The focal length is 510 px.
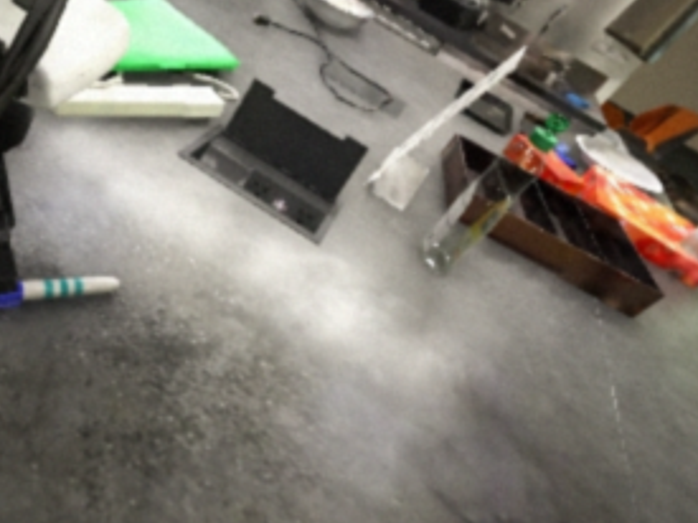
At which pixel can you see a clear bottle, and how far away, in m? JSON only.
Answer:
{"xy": [458, 232], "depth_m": 0.735}

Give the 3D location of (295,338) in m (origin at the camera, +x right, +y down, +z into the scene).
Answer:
(-0.060, 0.082, 0.541)

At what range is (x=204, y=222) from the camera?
59.2 centimetres

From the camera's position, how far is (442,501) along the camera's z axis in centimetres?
50.1

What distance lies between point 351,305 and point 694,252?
93.1 centimetres

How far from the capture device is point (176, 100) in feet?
2.246

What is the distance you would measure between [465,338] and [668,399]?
35.5 cm

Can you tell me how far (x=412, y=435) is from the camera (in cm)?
53.7

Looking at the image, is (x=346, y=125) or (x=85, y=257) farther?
(x=346, y=125)

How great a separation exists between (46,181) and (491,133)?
1.134 metres

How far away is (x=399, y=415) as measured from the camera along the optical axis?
547 millimetres

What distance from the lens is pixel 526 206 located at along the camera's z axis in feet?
3.606

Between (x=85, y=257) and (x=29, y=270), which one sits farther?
(x=85, y=257)

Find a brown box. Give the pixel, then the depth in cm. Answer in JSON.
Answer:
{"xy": [574, 237], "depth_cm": 108.3}

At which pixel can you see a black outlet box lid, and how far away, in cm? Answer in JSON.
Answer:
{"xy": [290, 133], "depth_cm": 76.2}

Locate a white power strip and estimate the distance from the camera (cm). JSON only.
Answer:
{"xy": [186, 97], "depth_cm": 70.2}

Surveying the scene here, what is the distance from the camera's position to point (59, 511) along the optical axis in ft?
1.014

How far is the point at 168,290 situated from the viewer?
0.491 metres

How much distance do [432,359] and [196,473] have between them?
13.23 inches

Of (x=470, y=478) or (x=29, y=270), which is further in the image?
(x=470, y=478)

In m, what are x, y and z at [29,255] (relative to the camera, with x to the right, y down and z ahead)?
(-0.300, -0.006, 0.427)
